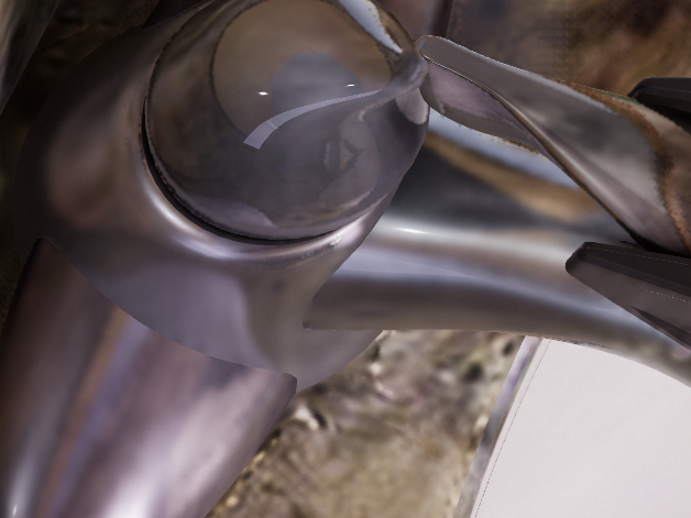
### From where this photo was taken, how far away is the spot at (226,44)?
0.877 metres

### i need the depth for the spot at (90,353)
0.931 metres

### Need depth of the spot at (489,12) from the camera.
0.974 metres

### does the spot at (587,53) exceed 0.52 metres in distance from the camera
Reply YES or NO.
YES

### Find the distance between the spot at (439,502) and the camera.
0.944 metres

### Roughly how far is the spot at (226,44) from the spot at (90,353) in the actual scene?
0.079 metres

